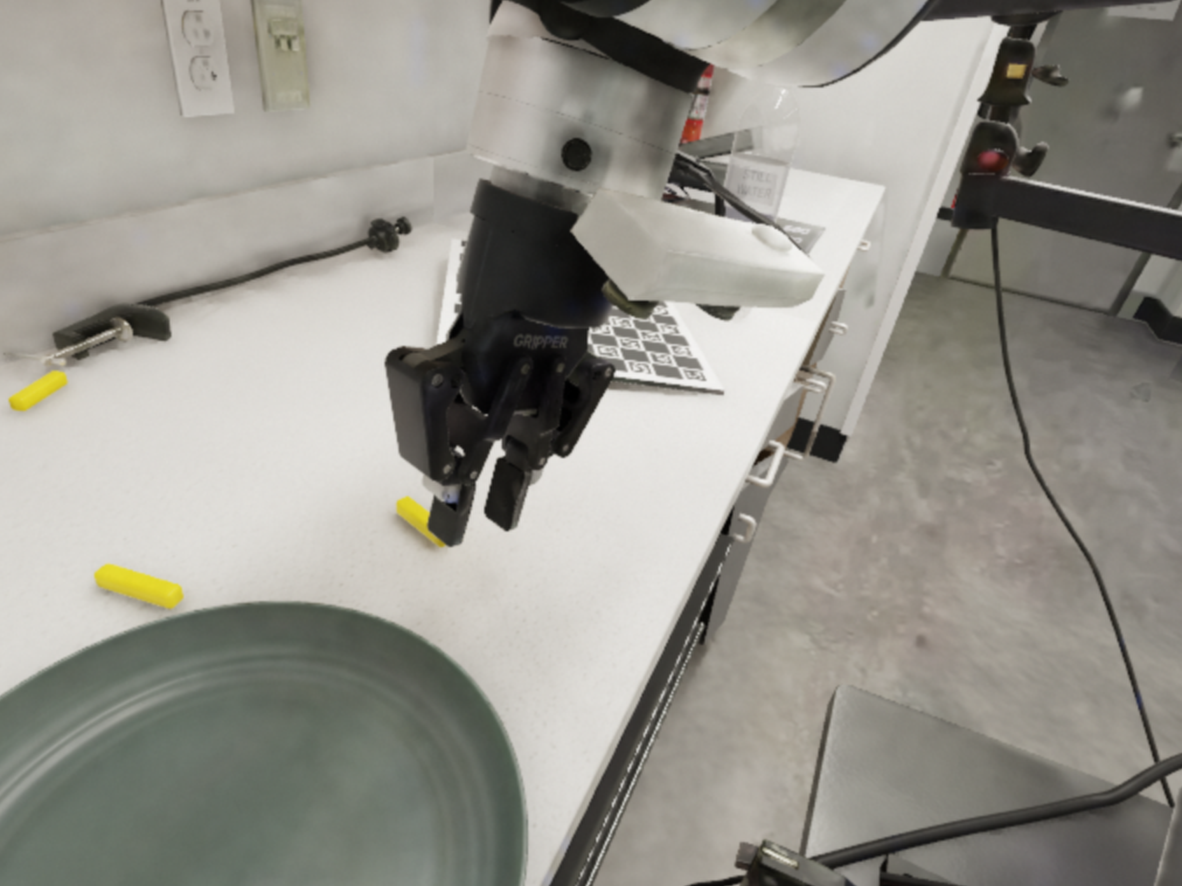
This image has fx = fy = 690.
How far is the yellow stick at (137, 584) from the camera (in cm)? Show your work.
True size ~ 5.4 cm
Endpoints: (94, 571), (182, 599)
Apparent size = sqrt((182 - 94)**2 + (599 - 571)**2) = 92 px
Depth = focal length * true size / apparent size = 690 * 5.4 / 92 = 40.5 cm
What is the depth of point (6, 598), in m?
0.399
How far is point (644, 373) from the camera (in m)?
0.715
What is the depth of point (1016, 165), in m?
0.491
